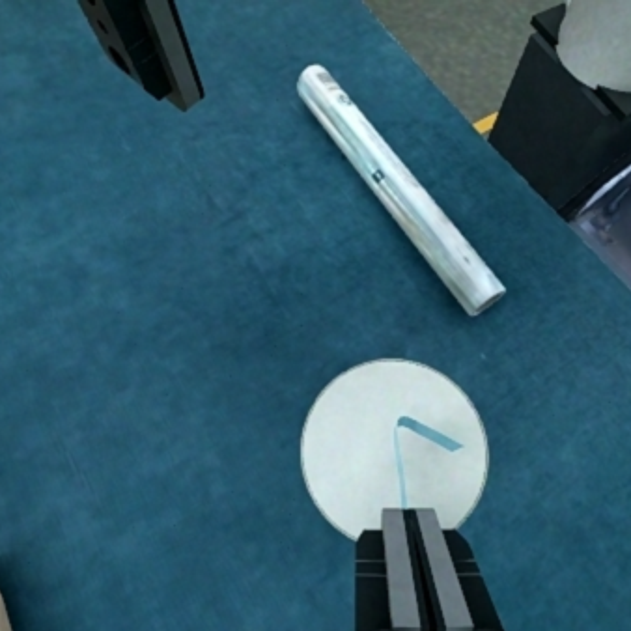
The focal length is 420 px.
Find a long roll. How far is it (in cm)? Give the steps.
Pixel: (368, 142)
Edges: (380, 201), (412, 175)
Size in pixels = √((412 − 380)² + (201 − 175)²) = 41 px
Real size ≈ 3.7 cm
Depth = focal length × real size / size in pixels = 420 × 3.7 / 41 = 37.9 cm
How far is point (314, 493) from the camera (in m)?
0.151
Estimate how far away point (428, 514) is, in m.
0.108
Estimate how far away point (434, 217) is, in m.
0.379
